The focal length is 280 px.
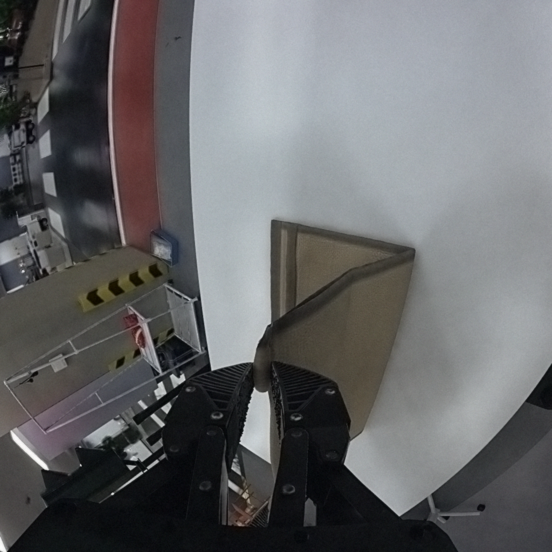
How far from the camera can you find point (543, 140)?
6.06 inches

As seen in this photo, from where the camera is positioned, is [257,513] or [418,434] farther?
[418,434]

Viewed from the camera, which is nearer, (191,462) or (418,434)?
(191,462)

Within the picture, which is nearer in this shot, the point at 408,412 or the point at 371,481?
the point at 408,412

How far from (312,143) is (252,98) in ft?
0.37

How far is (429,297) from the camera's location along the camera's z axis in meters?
0.29

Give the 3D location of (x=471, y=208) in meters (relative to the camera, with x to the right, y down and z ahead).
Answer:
(0.197, -0.068, 0.228)

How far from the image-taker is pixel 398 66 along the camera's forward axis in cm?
21.1

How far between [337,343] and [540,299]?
23.6cm

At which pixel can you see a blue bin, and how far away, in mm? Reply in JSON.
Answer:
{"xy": [173, 250], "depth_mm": 1979}

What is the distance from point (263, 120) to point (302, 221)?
0.476 ft

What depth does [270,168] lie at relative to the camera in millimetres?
352

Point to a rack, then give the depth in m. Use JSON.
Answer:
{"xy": [178, 306], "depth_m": 1.918}

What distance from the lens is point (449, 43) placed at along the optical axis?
169 millimetres

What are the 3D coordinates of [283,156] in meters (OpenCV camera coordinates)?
(0.010, -0.152, 0.334)

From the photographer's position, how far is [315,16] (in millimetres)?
227

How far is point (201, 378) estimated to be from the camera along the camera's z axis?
0.424ft

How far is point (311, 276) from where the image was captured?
1.222 feet

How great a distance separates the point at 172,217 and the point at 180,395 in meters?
2.01
